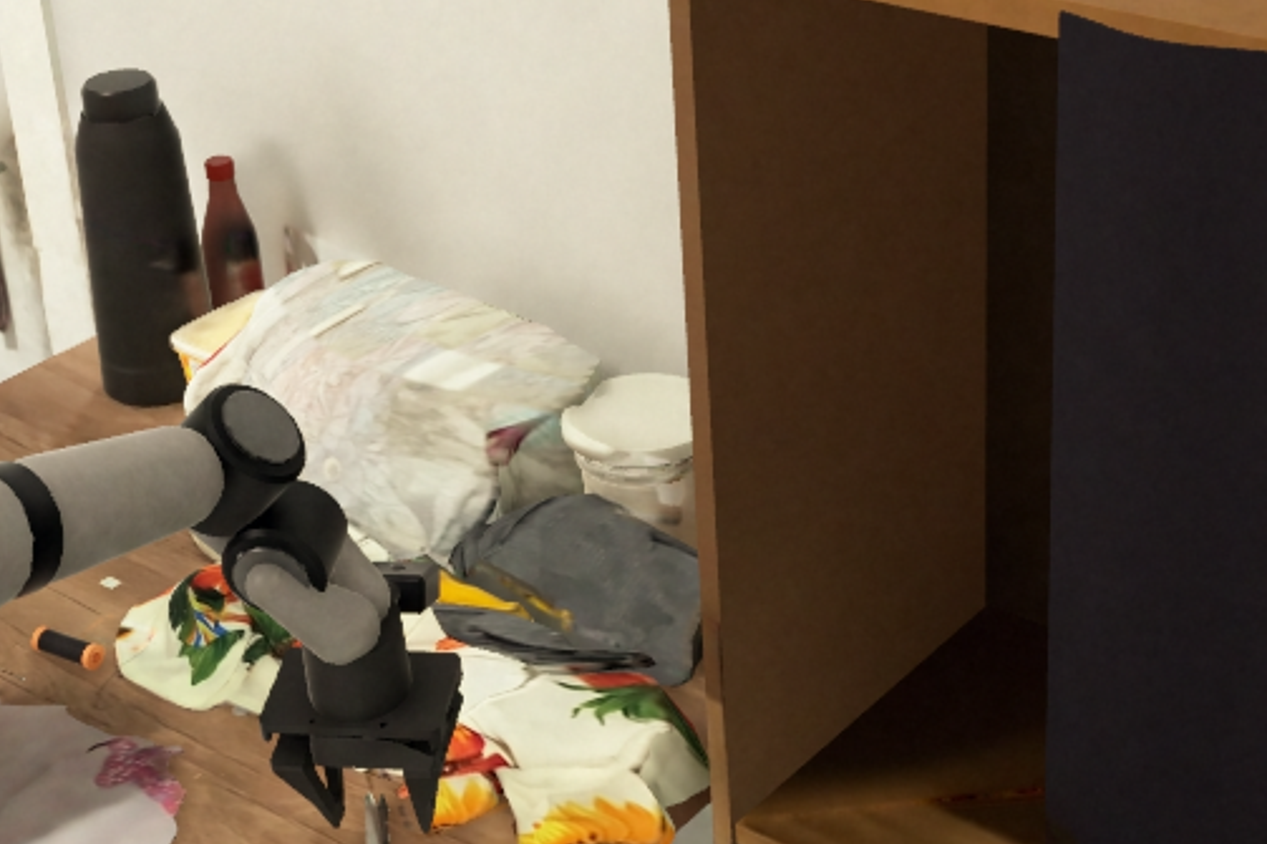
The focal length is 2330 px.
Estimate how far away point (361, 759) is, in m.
1.279
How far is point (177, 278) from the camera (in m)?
2.081
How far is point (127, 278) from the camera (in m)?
2.065
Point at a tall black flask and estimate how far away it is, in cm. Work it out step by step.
Position in the image: (137, 177)
Opposite edges: (130, 121), (164, 405)
Size in pixels = √((164 - 130)² + (405 - 121)²) = 286 px
Actual size ≈ 26.8 cm
Depth = focal length · actual size / size in pixels = 2330 · 26.8 / 286 = 218.3 cm
